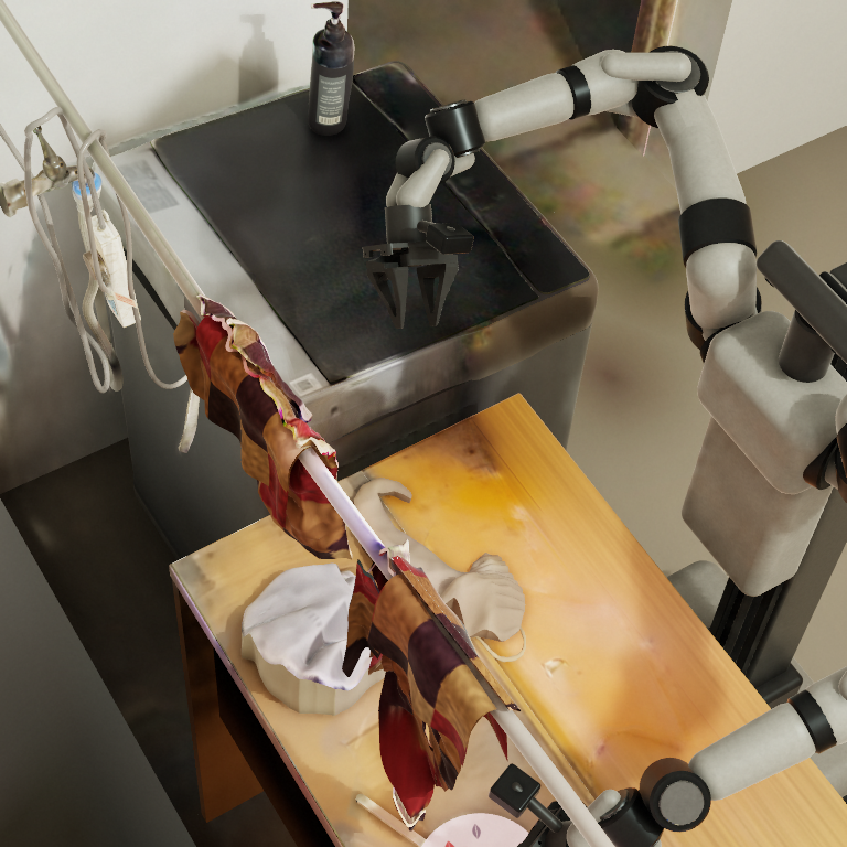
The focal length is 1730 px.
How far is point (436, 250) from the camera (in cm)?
207.2
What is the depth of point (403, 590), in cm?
159.9
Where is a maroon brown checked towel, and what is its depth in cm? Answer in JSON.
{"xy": [426, 661], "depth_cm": 157.5}
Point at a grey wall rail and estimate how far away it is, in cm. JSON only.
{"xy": [579, 811], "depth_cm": 148.0}
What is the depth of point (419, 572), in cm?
164.4
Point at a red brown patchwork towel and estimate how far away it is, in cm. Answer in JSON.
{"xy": [256, 407], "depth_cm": 172.6}
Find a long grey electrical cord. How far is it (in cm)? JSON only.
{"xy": [57, 257], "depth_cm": 220.3}
